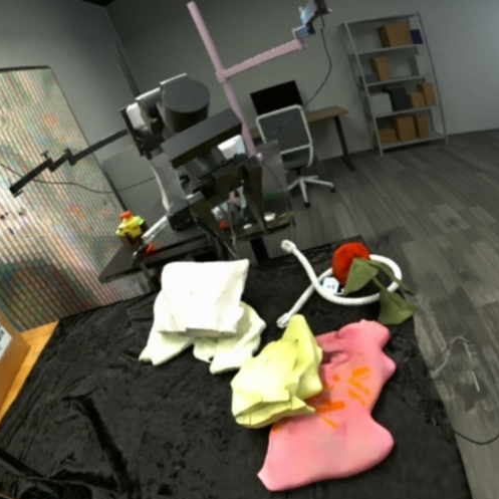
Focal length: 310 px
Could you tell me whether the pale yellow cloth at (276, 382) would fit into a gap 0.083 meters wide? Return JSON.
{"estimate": false}
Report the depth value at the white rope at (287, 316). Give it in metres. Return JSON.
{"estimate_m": 0.545}
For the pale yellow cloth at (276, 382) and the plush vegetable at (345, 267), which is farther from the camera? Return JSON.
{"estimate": "plush vegetable"}
